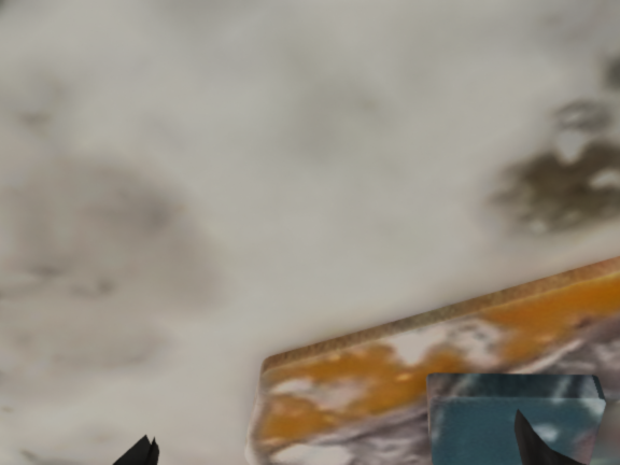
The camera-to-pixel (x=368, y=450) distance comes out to 0.21 metres.
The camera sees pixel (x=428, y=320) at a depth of 0.18 metres.
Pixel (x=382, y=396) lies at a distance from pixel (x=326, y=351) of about 0.02 metres.
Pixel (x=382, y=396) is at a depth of 0.19 metres.
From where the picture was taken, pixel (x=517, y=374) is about 0.19 metres away.
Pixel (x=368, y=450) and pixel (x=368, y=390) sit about 0.03 metres from each other.
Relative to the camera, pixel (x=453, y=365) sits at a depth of 0.18 metres.
